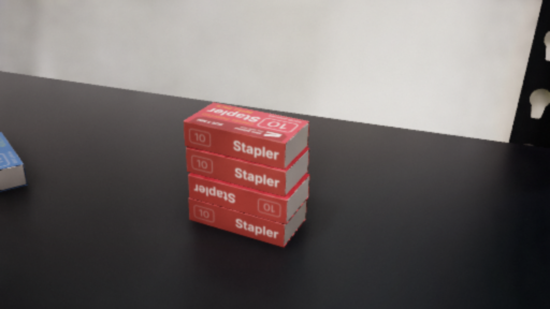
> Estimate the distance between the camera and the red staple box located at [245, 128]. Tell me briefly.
Looks like 24.4 centimeters.
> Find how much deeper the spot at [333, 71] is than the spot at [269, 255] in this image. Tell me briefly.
14.8 centimeters more distance.
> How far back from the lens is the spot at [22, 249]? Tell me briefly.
Around 24.7 centimeters.
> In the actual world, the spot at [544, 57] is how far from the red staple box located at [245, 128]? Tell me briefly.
Approximately 21.0 centimeters.
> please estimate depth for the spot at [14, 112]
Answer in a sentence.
I'd estimate 39.0 centimeters.
